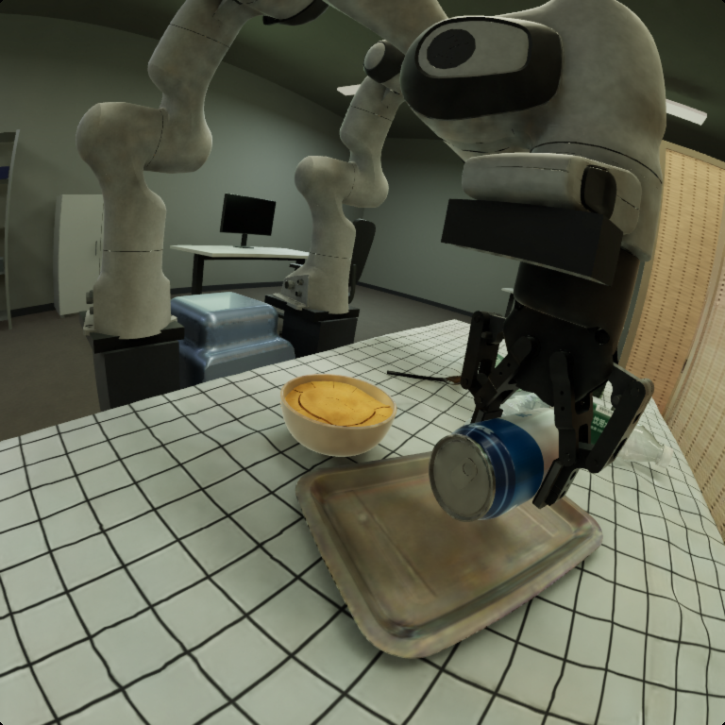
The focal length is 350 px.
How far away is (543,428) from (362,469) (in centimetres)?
16.3

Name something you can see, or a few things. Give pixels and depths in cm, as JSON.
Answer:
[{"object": "bowl", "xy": [296, 426], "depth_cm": 30.7}]

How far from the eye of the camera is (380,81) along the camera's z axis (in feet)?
1.830

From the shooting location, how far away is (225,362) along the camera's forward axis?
661mm

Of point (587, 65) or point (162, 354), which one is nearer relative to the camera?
point (587, 65)

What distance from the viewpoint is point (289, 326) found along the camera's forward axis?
2.992 ft

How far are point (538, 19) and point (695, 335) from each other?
1.022 metres

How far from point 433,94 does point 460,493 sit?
0.789ft

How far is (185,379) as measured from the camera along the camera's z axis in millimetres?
680

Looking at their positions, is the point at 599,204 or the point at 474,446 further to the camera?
the point at 474,446

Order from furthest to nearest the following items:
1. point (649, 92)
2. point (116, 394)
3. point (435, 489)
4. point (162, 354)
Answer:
1. point (162, 354)
2. point (116, 394)
3. point (435, 489)
4. point (649, 92)

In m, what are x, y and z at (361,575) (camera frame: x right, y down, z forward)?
(-0.001, 0.144, 0.209)

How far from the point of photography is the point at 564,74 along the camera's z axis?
124mm

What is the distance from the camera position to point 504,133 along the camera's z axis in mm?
178

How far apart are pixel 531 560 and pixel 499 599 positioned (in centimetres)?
6.8

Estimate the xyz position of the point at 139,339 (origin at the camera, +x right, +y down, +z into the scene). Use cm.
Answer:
(-37.2, -3.9, 50.5)

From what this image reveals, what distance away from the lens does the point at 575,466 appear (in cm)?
18.0

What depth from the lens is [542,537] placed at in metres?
0.259
